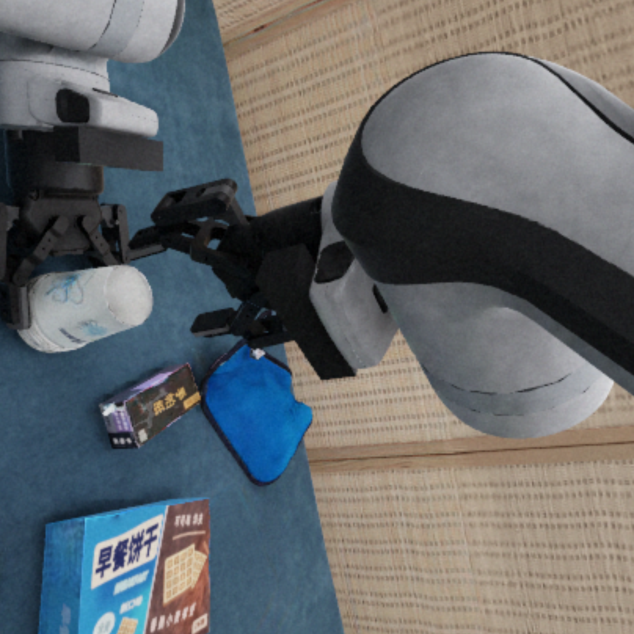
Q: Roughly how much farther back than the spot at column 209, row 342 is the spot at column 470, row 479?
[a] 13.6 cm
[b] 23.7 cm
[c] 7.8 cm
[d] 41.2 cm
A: d
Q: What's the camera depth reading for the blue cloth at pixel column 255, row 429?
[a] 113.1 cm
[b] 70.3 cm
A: b
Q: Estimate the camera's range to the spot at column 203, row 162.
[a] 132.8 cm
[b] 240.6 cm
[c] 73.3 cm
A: c
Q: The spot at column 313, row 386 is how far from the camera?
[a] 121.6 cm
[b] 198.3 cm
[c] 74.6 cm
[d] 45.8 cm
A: a
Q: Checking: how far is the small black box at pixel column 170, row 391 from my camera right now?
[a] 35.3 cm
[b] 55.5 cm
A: b
